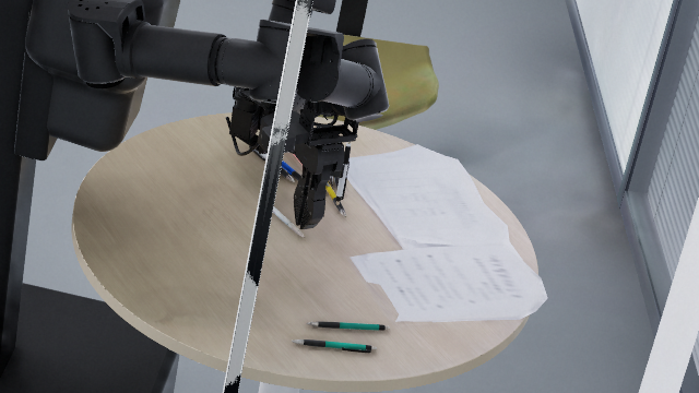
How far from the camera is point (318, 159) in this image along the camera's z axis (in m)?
4.085

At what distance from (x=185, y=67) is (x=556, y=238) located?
2.269 m

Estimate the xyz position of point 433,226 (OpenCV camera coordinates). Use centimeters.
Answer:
(15.6, 5.6, 440.3)

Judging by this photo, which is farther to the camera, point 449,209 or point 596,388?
point 596,388

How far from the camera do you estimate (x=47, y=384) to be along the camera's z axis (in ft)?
14.755

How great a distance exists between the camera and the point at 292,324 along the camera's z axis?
407.0 centimetres

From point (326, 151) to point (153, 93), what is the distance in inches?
81.80

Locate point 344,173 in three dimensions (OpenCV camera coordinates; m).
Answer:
(-0.009, -0.043, 4.276)

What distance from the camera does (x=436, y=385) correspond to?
5.262 metres

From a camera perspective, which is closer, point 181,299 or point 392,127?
point 181,299

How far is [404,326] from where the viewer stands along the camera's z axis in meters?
4.120

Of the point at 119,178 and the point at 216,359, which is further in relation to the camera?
the point at 119,178

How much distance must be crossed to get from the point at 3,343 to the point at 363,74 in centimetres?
98.1

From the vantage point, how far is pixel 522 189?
19.789 feet

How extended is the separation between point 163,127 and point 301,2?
1565mm

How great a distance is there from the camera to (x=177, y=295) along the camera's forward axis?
13.408ft

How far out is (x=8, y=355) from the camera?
4518 millimetres
